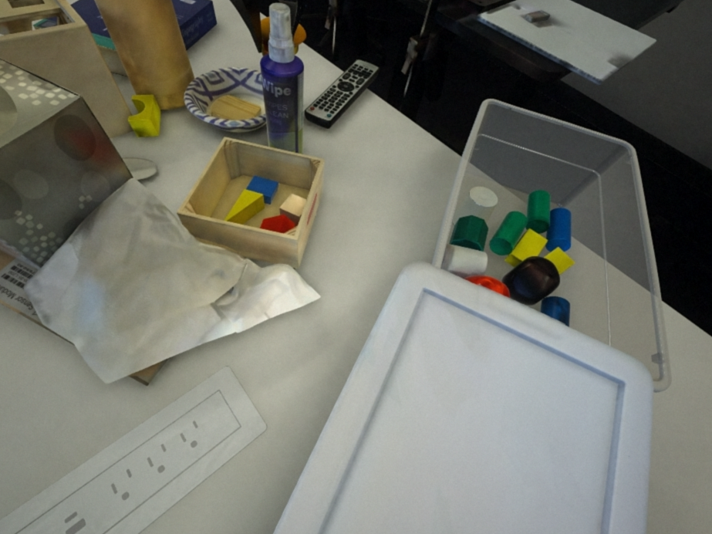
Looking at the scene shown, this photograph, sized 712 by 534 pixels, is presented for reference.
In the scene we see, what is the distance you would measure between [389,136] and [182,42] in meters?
0.34

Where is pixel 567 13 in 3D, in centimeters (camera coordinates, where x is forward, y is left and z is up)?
(53.2, -34.0, 40.8)

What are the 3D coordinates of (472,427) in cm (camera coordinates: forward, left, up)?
(23.4, -8.0, -11.0)

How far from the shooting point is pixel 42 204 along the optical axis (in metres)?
0.26

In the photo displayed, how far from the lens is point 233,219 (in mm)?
396

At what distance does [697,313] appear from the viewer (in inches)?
54.86

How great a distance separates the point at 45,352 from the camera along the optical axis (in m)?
0.32

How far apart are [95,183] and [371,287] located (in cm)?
29.3

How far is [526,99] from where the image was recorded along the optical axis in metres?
1.29

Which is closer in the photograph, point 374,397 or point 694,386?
point 374,397

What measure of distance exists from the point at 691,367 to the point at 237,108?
0.71 metres

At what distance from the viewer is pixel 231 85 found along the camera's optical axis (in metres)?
0.55

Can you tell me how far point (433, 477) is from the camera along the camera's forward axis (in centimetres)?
22.0

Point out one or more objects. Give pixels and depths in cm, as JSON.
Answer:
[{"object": "spray bottle", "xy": [286, 119], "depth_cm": 42.5}, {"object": "crumpled sheet", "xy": [169, 298], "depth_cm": 30.0}, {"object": "white rectangular slab", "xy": [609, 45], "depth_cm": 48.8}]

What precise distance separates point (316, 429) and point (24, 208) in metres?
0.30

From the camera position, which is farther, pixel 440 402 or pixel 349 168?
pixel 349 168

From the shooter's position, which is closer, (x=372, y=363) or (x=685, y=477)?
(x=372, y=363)

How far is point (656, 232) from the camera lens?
63.51 inches
